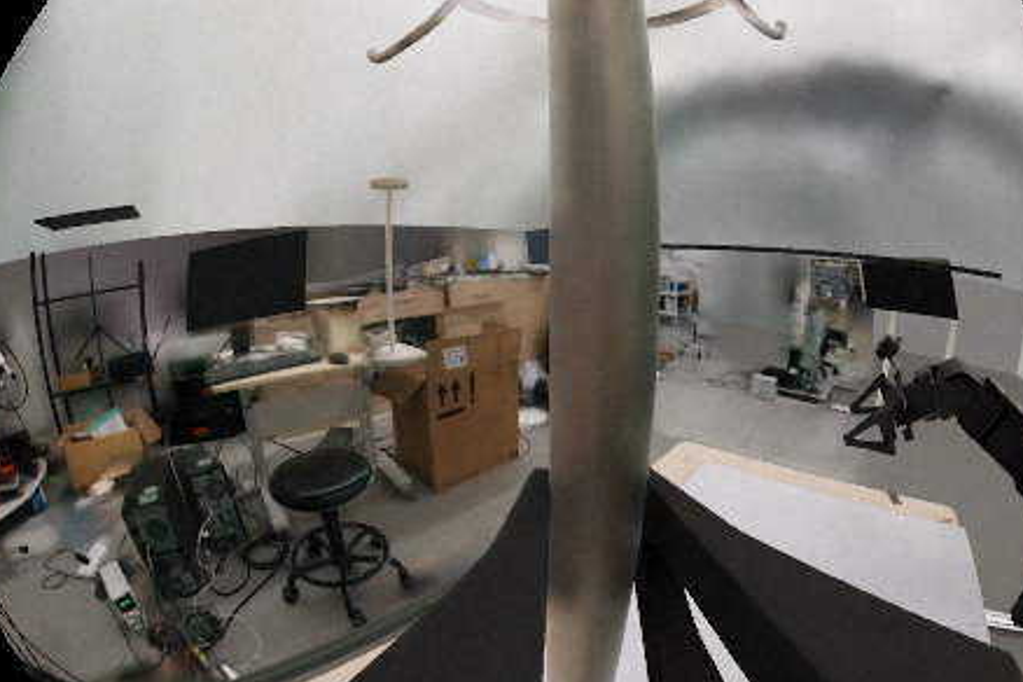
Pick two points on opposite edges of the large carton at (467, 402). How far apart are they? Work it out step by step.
True span ~ 65.6 cm
Edges: (392, 433), (518, 382)
Apparent span = sqrt((518 - 392)**2 + (433 - 382)**2) = 136 px
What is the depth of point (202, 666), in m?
0.61
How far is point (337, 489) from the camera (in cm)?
91.9
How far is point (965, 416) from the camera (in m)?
0.33
